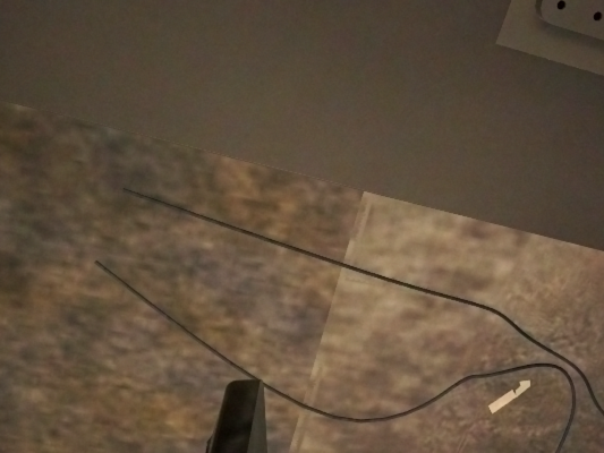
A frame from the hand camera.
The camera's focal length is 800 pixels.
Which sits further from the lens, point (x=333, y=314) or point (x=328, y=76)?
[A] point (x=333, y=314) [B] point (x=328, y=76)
A
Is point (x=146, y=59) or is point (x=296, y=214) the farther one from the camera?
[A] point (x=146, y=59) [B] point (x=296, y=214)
B
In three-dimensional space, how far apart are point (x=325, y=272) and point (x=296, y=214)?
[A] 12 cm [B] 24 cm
A
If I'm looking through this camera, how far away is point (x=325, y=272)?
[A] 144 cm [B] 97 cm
A
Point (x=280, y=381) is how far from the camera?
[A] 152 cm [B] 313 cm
A
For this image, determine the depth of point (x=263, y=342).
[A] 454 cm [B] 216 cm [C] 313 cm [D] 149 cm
D
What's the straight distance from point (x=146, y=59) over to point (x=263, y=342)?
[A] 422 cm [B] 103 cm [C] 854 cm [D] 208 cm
B
